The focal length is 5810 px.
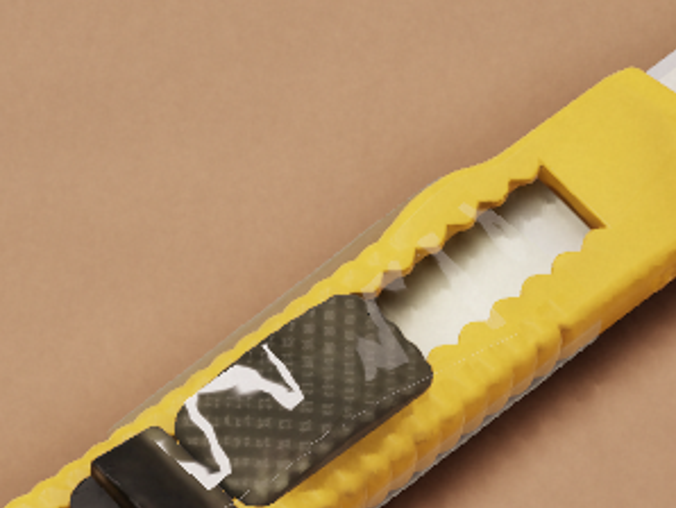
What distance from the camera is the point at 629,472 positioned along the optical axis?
1.988 ft

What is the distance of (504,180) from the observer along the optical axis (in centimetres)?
61.6

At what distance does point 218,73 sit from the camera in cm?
63.7

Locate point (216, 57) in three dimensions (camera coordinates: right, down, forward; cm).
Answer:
(-1.3, -2.2, 63.8)

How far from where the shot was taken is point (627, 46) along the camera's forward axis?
638 millimetres

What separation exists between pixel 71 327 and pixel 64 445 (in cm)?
1.5

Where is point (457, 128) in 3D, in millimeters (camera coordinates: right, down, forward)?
(13, -14, 632)

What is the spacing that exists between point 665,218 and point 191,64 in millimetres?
58

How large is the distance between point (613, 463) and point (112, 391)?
0.054 metres

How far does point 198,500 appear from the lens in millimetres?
591

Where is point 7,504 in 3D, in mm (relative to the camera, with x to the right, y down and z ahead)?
(-34, 26, 593)

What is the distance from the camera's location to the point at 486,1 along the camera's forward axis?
0.642m

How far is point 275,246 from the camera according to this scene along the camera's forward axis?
0.624 m

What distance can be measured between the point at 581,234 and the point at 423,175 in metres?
0.021

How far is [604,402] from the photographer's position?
2.005 ft

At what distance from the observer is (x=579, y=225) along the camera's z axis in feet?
2.027
